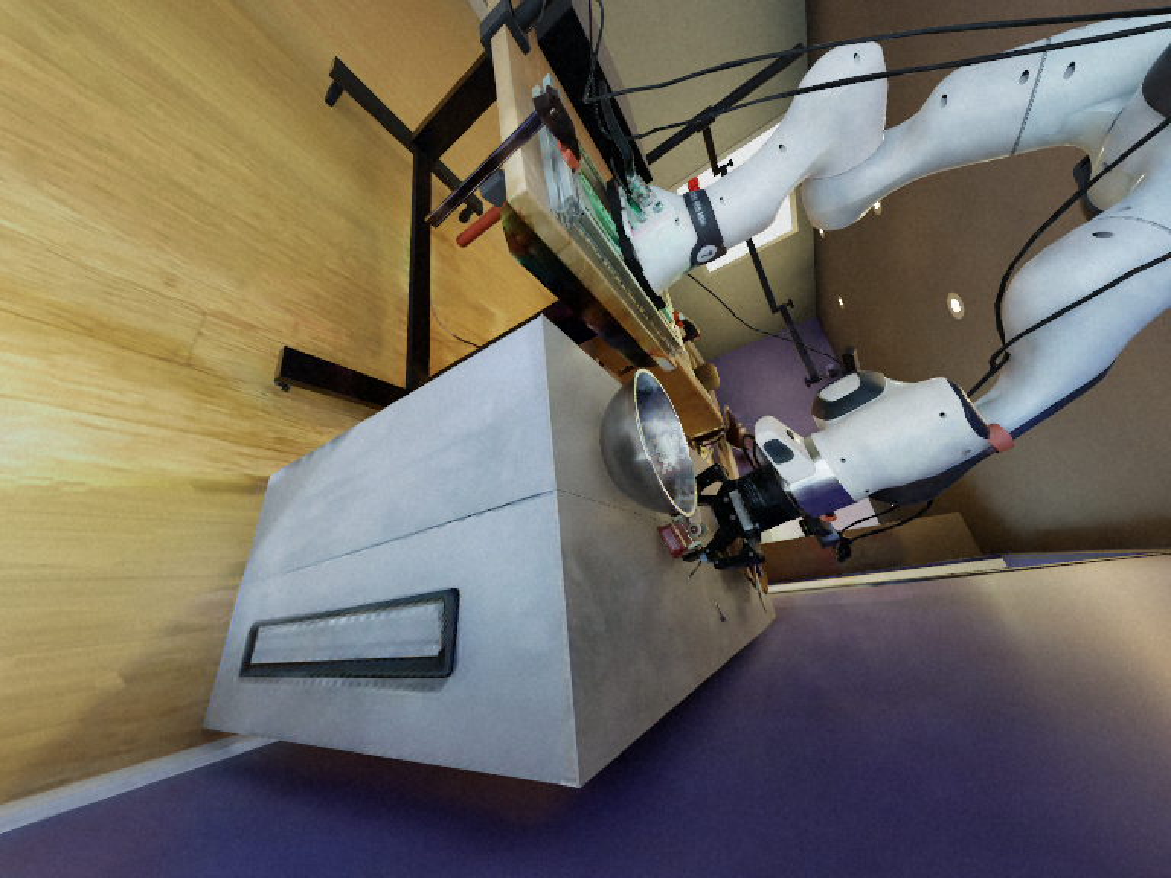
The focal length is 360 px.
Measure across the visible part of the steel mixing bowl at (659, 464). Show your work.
Physical size ≈ 15.8 cm
Edges: (623, 385), (665, 513)
Size in pixels = sqrt((665 - 623)^2 + (513 - 385)^2) = 135 px
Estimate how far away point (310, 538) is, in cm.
59.2
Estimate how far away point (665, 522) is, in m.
0.577
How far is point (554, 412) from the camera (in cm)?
38.9
